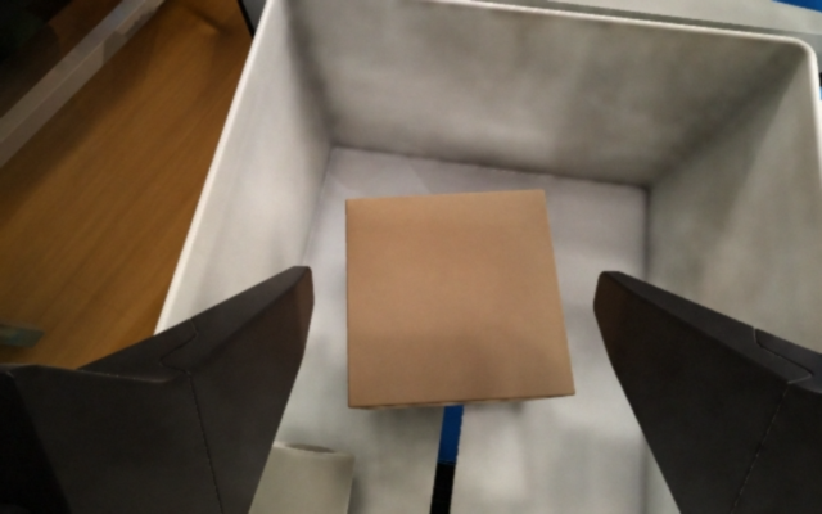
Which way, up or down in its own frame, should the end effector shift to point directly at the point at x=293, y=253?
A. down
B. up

A. down

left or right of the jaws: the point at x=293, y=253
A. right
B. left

B. left

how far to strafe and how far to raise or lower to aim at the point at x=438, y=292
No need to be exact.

0cm left; 1cm down

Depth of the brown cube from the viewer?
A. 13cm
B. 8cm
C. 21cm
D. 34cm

A. 13cm

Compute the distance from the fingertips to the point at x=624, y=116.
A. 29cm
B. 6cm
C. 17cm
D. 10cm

D. 10cm

